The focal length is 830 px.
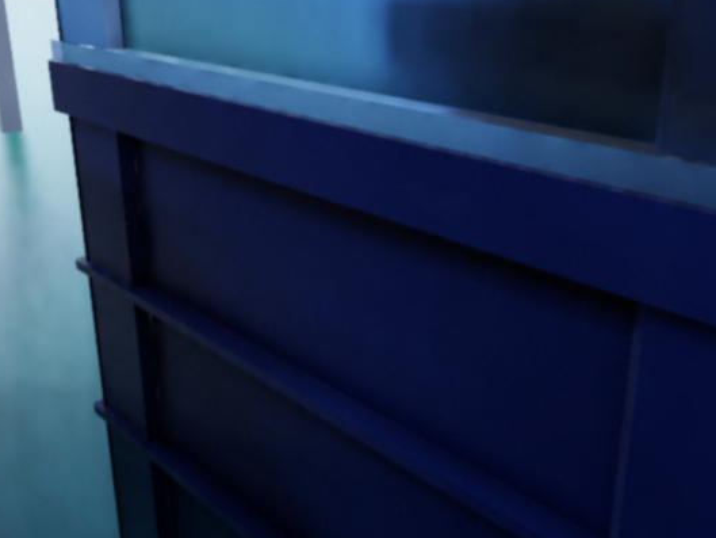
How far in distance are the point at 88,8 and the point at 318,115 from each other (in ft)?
0.417

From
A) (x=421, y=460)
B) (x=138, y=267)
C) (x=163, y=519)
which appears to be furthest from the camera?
(x=163, y=519)

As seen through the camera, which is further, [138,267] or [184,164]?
[138,267]

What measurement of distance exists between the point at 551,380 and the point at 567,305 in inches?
0.75

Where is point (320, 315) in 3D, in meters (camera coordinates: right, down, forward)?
(-0.011, 0.013, 0.243)

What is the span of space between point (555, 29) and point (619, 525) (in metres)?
0.102

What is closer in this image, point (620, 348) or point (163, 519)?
point (620, 348)

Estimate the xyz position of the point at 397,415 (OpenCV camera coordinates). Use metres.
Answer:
(0.011, 0.040, 0.229)

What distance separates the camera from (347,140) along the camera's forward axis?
199 millimetres

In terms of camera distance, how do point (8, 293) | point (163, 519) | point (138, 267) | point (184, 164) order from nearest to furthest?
point (184, 164)
point (138, 267)
point (163, 519)
point (8, 293)

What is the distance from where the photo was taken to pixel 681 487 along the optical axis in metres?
0.161

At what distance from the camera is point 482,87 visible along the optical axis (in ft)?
0.581

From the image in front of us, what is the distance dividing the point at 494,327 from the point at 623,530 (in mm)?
50

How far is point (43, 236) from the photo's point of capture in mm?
835

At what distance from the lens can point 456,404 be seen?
210 millimetres

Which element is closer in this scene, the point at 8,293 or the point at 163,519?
the point at 163,519

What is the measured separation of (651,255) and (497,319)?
0.167 feet

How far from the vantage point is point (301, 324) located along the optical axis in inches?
9.89

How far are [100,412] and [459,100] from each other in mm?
249

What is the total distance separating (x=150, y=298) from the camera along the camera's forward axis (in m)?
0.307

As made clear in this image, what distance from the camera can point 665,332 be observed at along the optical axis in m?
0.154

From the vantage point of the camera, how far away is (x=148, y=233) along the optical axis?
12.18 inches

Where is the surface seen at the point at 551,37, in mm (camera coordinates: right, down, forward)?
(38, -46, 161)
